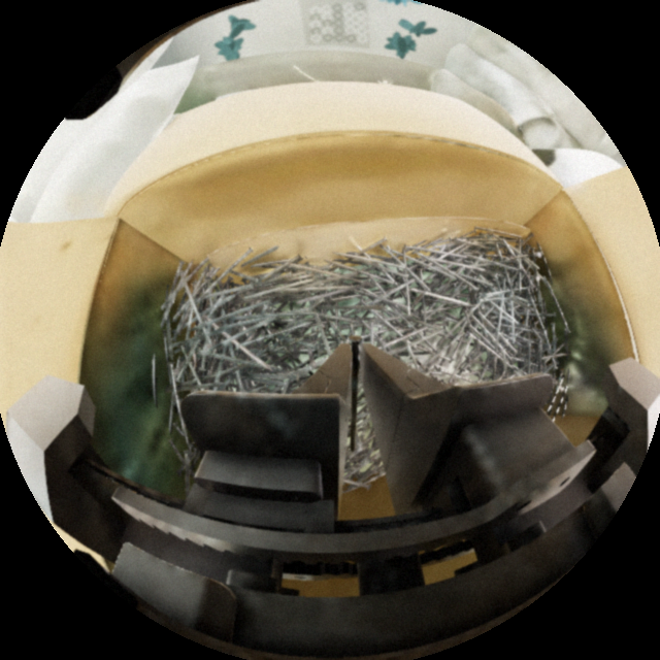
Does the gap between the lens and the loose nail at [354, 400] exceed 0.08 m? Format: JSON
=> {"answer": true}
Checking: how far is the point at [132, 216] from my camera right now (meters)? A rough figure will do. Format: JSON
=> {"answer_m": 0.12}
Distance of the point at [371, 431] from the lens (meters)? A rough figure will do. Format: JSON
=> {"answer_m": 0.20}
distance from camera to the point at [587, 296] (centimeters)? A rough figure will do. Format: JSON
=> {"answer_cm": 14}
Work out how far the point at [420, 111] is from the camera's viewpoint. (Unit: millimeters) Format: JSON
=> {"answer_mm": 144}
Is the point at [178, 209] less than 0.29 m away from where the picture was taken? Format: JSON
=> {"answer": true}
